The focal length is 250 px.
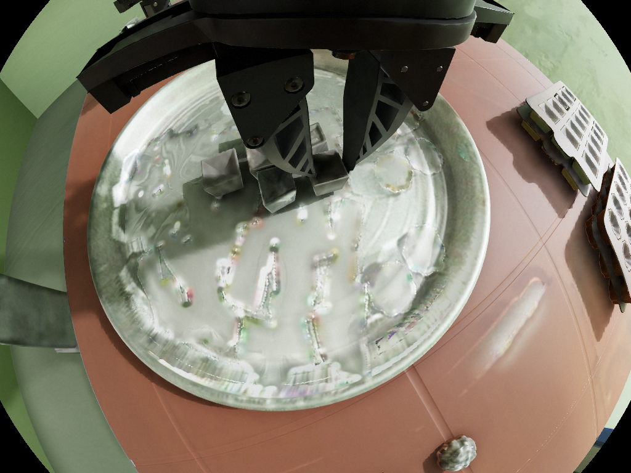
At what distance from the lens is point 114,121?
0.194 meters

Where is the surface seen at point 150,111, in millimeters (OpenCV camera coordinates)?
(-151, -115, 168)

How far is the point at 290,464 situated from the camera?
0.325 feet

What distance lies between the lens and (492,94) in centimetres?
19.5

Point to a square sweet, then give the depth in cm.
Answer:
(270, 181), 14.1 cm

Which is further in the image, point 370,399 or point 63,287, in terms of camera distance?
point 63,287

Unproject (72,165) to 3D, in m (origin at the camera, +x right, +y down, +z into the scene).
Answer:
(-0.288, -0.084, 0.179)

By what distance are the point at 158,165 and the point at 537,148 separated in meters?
0.362

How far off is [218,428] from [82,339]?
13.4 centimetres

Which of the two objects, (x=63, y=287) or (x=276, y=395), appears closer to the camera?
(x=276, y=395)

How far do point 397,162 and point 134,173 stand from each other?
0.693ft

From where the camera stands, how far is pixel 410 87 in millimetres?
69

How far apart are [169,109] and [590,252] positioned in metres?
0.439

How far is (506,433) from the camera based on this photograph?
0.308 ft

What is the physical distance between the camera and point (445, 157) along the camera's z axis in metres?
0.159

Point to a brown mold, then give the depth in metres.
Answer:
(592, 227), 0.122 metres

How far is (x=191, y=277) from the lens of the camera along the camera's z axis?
0.136m

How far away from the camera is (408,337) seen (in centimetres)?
11.0

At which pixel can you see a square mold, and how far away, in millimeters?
(553,101), 154 millimeters

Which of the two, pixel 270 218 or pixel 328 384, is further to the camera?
pixel 270 218

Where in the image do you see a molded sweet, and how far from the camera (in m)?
(329, 165), 0.140 m
